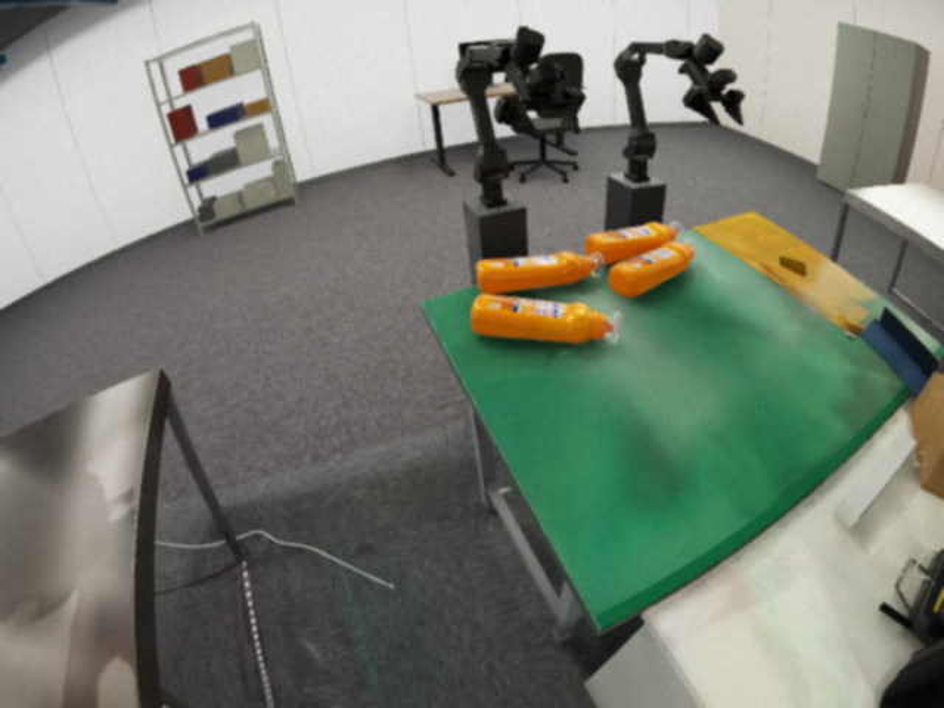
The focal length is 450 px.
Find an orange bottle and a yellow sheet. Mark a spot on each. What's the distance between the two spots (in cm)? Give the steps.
Orange bottle: at (552, 320), depth ≈ 85.7 cm
Yellow sheet: at (788, 266), depth ≈ 92.3 cm
Gap across the image ≈ 65.9 cm
Depth gap = 92.3 − 85.7 = 6.6 cm
Distance = √(gap across the image² + depth gap²) = √(65.9² + 6.6²) = 66.2 cm
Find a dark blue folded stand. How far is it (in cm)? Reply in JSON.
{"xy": [913, 363], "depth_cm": 67.2}
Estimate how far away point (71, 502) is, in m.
0.61
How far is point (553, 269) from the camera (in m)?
1.00
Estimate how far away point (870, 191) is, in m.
1.42
